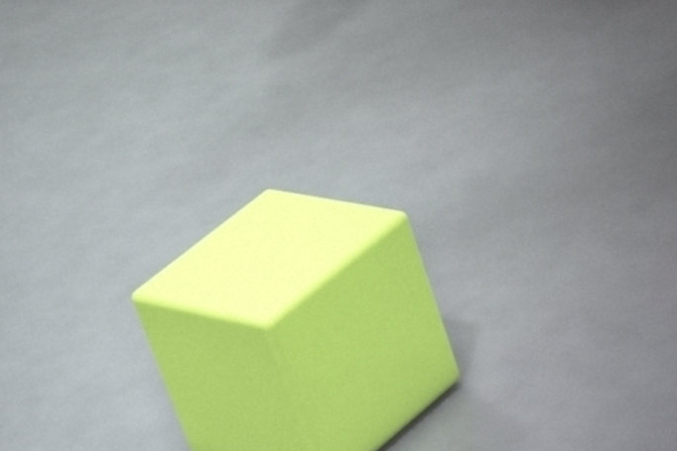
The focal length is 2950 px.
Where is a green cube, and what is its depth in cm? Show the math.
Position in the image: (341, 366)
Edge pixels: (167, 391), (430, 289)
Apparent span = √((430 - 167)² + (391 - 289)²) = 282 px
Physical span ≈ 4.2 cm
Distance from the camera = focal length · physical span / apparent span = 2950 · 4.2 / 282 = 43.9 cm
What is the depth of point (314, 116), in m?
0.539
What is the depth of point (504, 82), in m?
0.525
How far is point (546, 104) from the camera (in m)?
0.512
